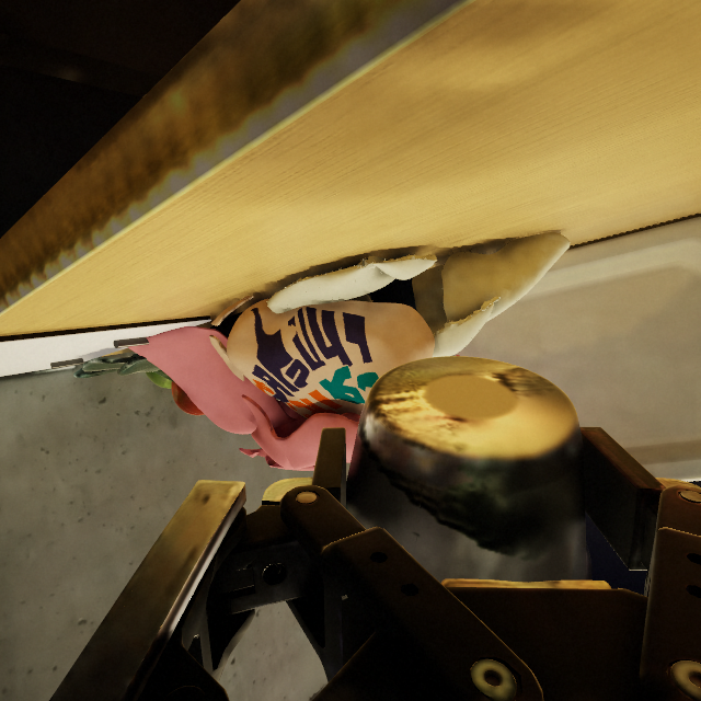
point-to-point distance the white crumpled cloth at (479,279)–the white flat board at (14,348):
37.0cm
the white flat board at (14,348) observed depth:
41.0cm
depth at the surface at (285,366):
40.6cm
